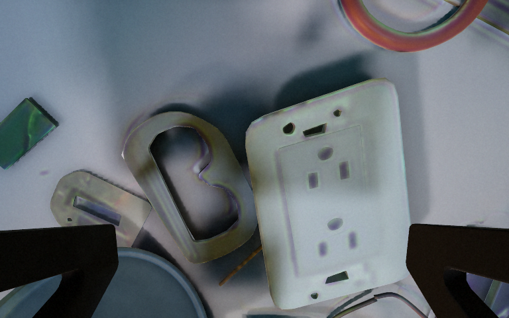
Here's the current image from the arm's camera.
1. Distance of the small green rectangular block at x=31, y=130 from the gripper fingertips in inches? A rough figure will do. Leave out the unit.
6
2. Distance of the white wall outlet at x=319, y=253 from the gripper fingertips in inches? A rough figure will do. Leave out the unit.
3
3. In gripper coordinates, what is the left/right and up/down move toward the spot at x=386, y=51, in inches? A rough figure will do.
right 3, then up 3
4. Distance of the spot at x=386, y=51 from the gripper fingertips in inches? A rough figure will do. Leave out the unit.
5
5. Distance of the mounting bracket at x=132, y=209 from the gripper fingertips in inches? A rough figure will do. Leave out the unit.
4
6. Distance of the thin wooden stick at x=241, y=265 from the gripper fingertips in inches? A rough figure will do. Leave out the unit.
4
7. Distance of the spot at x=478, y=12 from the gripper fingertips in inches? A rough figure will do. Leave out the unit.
6
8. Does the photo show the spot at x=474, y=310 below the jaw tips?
yes
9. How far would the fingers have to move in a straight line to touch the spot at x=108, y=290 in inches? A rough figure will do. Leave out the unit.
4
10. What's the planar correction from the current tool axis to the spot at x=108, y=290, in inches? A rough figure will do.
left 3, then down 2
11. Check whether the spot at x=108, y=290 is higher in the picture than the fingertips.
no
